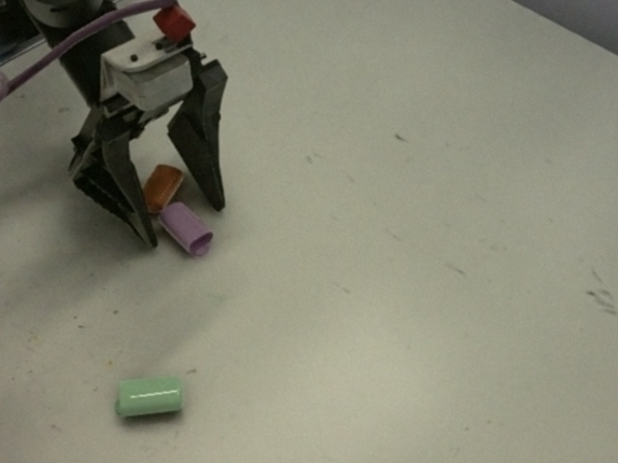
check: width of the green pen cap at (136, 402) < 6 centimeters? yep
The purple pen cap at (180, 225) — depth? roughly 84.8 centimeters
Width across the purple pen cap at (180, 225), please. roughly 2.4 centimeters
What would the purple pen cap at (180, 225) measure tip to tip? roughly 4.8 centimeters
